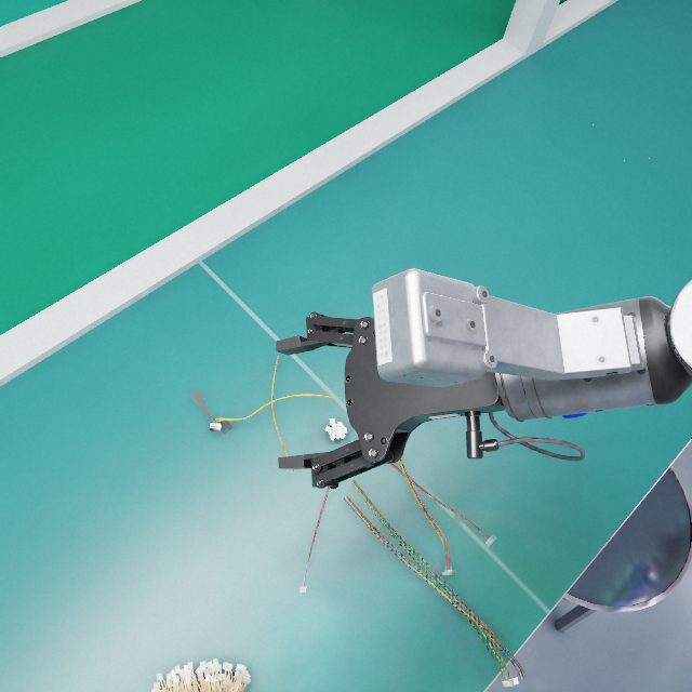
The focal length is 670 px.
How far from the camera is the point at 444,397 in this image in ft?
1.264

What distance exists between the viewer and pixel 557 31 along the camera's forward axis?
37.01 inches

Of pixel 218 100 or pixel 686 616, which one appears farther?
pixel 686 616

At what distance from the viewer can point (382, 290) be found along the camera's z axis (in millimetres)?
278

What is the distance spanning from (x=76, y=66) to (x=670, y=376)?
0.770 metres

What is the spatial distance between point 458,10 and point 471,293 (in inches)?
32.09

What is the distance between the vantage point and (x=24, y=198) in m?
0.703

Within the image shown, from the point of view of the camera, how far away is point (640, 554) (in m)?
0.968

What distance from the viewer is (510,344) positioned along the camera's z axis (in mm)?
293

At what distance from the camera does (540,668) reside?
4.249 feet

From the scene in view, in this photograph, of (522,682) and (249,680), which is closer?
(249,680)

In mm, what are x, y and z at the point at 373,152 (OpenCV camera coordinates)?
(33, -228, 793)

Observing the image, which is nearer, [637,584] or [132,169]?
[132,169]

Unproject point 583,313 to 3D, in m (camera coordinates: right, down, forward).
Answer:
(0.114, -0.016, 0.323)

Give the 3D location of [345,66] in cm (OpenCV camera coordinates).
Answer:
(-0.1, -36.1, 86.5)

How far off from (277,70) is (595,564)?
2.625 feet

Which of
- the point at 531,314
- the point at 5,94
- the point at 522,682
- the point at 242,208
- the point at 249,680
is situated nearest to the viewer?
the point at 531,314

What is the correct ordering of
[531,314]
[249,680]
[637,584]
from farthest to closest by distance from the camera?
[637,584] > [249,680] > [531,314]

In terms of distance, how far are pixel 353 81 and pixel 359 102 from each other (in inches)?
1.50

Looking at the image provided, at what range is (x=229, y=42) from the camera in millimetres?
864

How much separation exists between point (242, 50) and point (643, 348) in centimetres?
70.9

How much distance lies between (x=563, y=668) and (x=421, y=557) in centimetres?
94.1

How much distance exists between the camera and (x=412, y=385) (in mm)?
396
